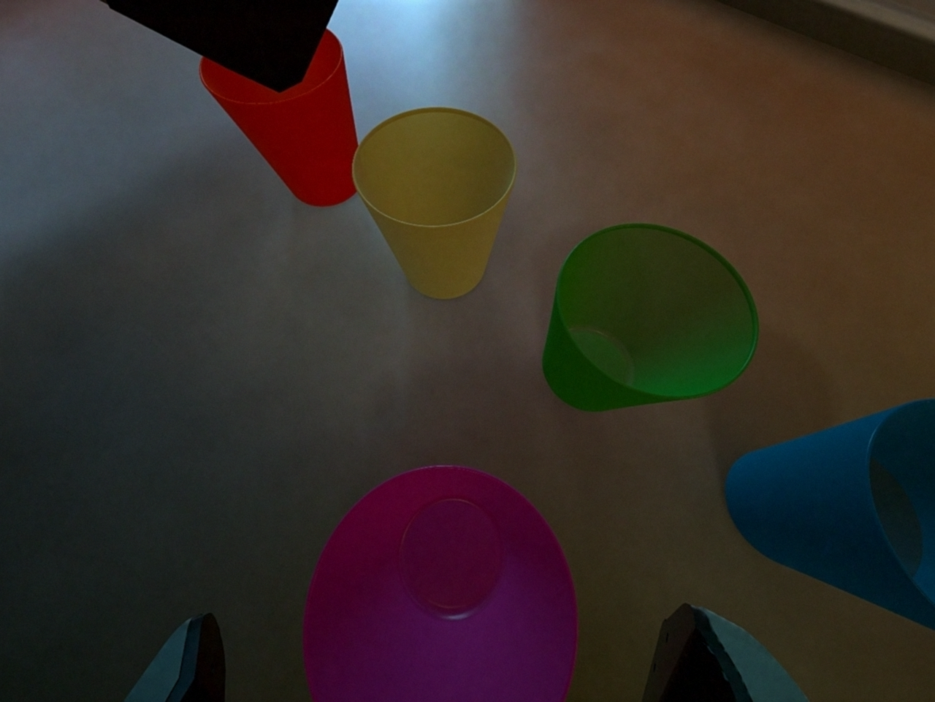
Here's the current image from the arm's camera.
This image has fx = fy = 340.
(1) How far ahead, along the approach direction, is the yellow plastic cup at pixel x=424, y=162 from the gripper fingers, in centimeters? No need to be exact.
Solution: 17 cm forward.
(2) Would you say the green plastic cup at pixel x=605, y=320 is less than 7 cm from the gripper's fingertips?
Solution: nope
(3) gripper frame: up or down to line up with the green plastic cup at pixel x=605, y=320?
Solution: The gripper should go up.
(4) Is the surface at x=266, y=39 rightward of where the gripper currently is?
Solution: nope
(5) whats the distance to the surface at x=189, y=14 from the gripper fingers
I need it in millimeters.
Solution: It measures 129 mm.
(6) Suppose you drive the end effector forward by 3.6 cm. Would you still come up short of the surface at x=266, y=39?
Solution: nope
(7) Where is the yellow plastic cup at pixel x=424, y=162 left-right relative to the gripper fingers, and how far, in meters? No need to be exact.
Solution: Best guess: 0.02 m left.
